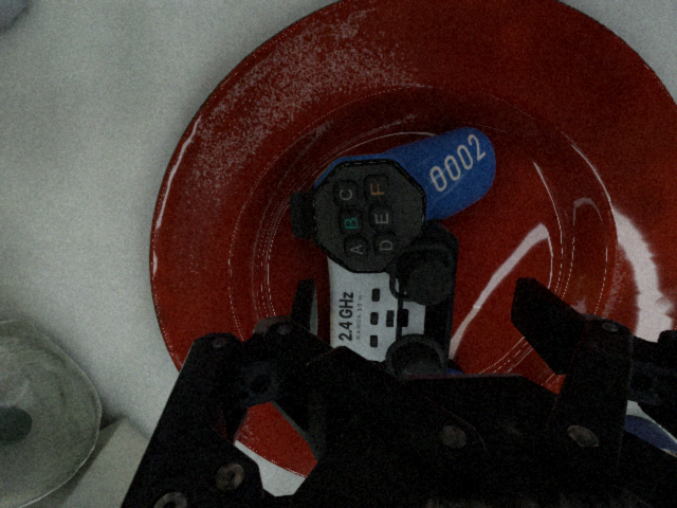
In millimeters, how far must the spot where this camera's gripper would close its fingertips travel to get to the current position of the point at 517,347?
92

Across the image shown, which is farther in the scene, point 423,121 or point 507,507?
point 423,121

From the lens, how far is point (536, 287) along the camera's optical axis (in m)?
0.141

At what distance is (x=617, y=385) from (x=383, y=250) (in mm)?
83

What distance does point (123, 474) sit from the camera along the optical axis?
20.3 cm

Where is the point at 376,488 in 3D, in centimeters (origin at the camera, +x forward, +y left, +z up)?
(6.5, -0.7, -4.3)

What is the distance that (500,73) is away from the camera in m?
0.147

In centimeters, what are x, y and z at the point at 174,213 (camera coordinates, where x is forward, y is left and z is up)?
(15.8, 7.2, 1.8)

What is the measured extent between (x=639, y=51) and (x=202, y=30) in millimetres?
193

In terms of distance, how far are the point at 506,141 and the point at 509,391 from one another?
0.406 feet

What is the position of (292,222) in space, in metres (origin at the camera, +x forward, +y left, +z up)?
(0.155, 0.020, 0.013)

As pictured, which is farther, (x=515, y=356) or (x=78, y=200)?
(x=515, y=356)

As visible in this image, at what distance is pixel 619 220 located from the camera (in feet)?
0.554

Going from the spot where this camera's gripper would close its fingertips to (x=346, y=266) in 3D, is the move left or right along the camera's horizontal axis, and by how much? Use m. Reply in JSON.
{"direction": "left", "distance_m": 0.029}

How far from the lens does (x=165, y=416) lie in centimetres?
7.7

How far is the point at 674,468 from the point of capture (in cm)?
6.9

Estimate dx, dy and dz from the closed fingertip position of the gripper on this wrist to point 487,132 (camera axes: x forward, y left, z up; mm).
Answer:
(0, -37, 70)

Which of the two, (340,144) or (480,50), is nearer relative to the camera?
(480,50)

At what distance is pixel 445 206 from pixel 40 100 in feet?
0.615

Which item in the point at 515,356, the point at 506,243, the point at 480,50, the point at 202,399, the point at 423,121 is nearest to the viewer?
the point at 202,399

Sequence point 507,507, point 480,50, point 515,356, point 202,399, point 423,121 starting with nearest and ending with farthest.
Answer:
point 507,507, point 202,399, point 480,50, point 423,121, point 515,356

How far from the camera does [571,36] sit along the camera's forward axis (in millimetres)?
137

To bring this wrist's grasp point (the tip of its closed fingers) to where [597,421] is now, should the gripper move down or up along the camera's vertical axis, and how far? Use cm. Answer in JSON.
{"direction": "down", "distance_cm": 1.9}

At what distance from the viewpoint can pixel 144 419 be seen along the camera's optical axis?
0.224m

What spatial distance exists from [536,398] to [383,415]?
0.132 feet

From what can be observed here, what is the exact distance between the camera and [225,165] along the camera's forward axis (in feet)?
0.510

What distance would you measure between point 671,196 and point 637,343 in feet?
0.298
